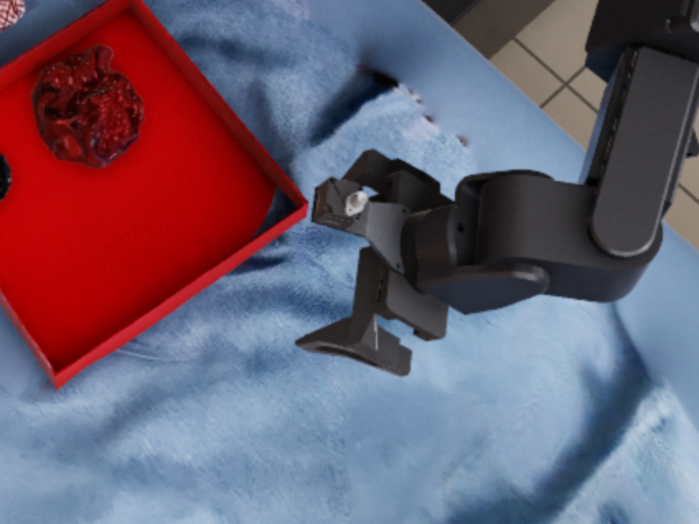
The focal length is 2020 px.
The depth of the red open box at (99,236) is 5.2ft.
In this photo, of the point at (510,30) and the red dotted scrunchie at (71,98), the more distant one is the point at (510,30).
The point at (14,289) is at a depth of 5.1ft.
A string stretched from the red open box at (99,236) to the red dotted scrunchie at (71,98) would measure 0.4ft.
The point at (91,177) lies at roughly 5.3ft from the camera.
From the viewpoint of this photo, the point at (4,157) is 5.2ft away.
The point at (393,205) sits 4.4ft from the camera.
